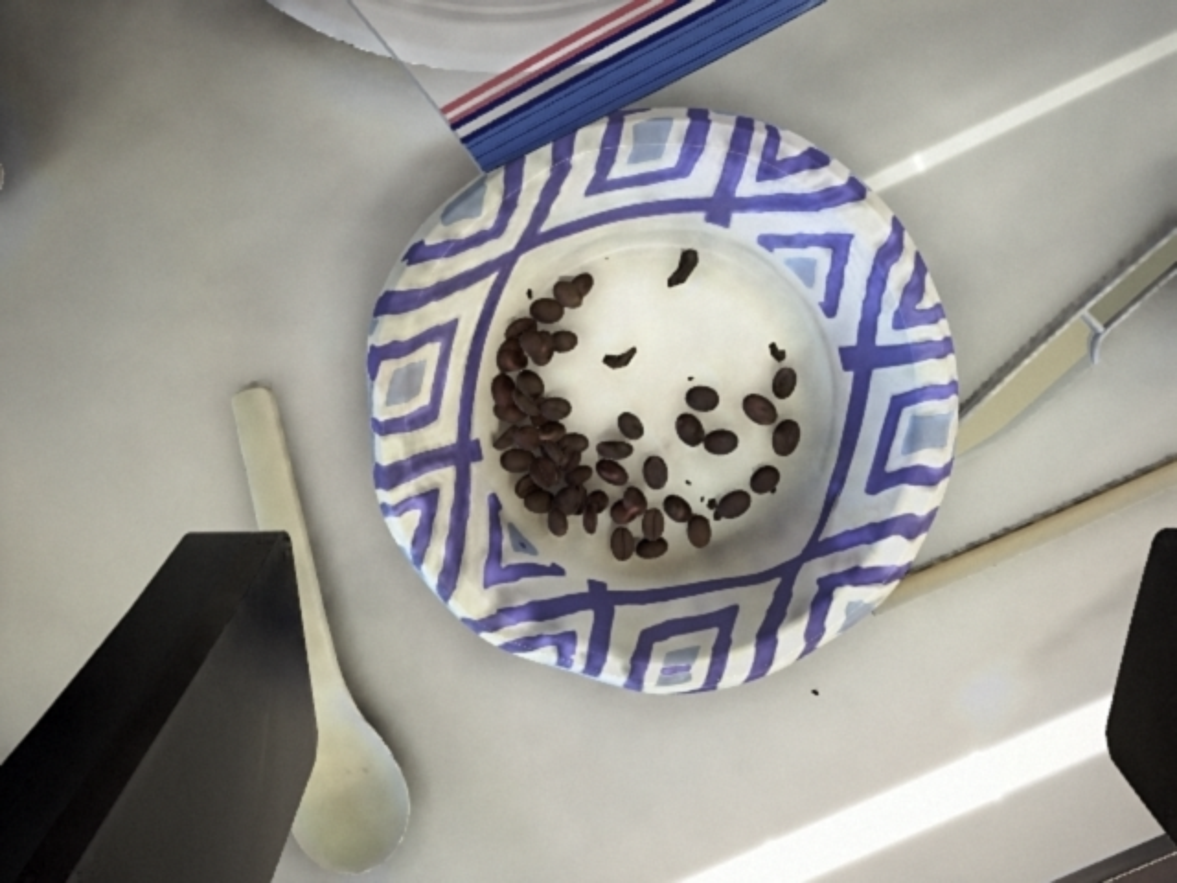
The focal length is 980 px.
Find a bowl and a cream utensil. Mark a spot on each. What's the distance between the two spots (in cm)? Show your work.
Bowl: pixel (708, 219), depth ≈ 27.2 cm
Cream utensil: pixel (984, 422), depth ≈ 28.2 cm
Offset across the image ≈ 9.8 cm
Depth offset = 28.2 - 27.2 = 1.0 cm
Total distance = √(offset across the image² + depth offset²) = √(9.8² + 1.0²) = 9.9 cm
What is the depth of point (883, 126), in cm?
27.8
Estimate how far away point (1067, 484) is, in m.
0.286
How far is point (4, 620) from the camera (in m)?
0.297
